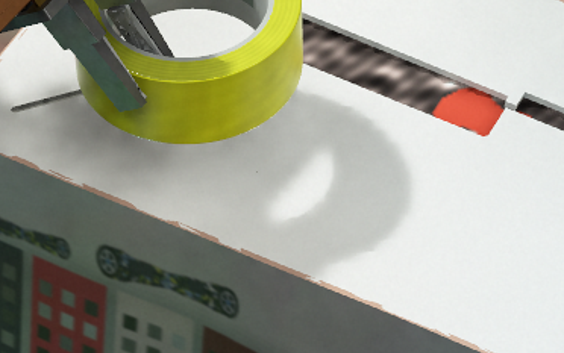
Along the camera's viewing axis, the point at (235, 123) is 1.60 m out.
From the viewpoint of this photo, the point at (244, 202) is 1.66 m away.
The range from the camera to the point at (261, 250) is 1.64 m.
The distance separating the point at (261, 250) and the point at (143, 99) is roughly 0.11 m.
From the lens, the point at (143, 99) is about 1.58 m away.
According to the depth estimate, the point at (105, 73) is 1.57 m from the camera.
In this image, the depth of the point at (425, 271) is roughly 1.64 m.
